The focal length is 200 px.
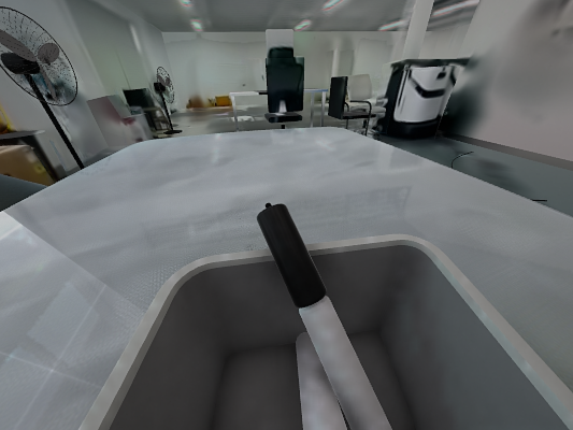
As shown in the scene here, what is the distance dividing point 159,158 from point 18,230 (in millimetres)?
262

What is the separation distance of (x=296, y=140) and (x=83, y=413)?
561mm

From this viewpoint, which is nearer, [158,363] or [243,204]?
[158,363]

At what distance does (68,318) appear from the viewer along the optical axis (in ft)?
0.462

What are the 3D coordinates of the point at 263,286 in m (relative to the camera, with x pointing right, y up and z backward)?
(-0.011, -0.035, -0.098)

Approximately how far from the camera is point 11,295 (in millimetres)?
157

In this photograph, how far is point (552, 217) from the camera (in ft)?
0.777

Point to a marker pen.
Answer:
[357, 407]

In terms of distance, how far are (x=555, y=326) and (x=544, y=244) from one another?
4.14 inches

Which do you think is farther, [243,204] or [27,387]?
[243,204]

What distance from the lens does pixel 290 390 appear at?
105 millimetres

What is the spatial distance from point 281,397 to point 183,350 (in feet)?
0.195

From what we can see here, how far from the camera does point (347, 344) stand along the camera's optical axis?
7.4cm

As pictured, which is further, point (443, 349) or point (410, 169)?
point (410, 169)

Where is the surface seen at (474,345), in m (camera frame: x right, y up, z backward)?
(0.063, -0.044, -0.070)

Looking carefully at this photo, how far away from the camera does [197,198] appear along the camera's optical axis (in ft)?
0.944

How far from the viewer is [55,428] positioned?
9.5cm

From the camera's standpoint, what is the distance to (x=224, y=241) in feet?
0.686
